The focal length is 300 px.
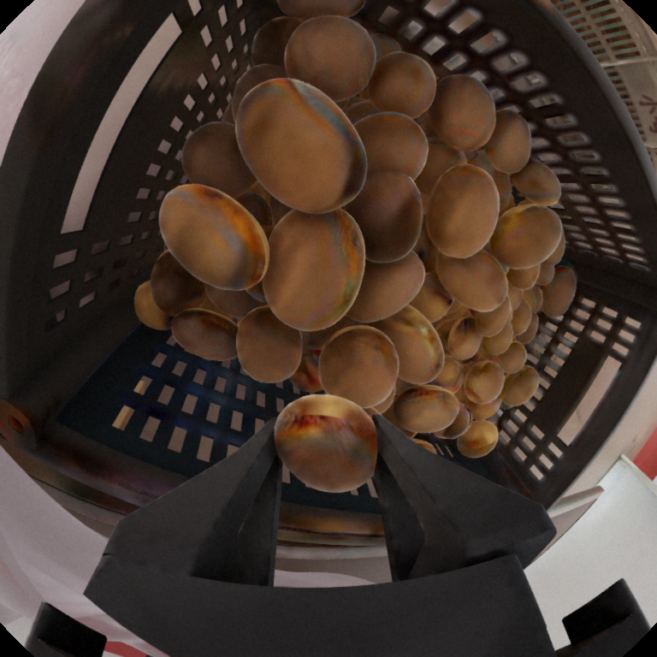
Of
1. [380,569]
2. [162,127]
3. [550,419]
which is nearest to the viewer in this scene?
[162,127]

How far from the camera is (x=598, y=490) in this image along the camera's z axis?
1.321ft

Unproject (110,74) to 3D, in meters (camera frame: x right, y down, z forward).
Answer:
(-0.088, -0.102, 0.069)

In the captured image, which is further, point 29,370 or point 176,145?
point 176,145

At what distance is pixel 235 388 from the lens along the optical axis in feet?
0.783

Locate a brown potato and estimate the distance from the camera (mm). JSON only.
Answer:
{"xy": [330, 440], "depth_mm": 83}

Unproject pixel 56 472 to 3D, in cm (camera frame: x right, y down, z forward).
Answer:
(-19.7, 10.4, 13.8)

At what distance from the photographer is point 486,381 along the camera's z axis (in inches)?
10.88

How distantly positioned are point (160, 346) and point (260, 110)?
0.208 metres

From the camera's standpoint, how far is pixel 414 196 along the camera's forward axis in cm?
14.1

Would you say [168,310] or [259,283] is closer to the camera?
[259,283]

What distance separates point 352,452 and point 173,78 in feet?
0.659

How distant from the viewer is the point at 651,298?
0.654ft

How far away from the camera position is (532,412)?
32.2 cm

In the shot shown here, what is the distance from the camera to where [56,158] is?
6.9cm

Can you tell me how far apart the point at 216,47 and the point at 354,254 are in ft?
0.557

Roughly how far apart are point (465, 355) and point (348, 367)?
0.130m

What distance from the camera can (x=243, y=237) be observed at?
0.121m
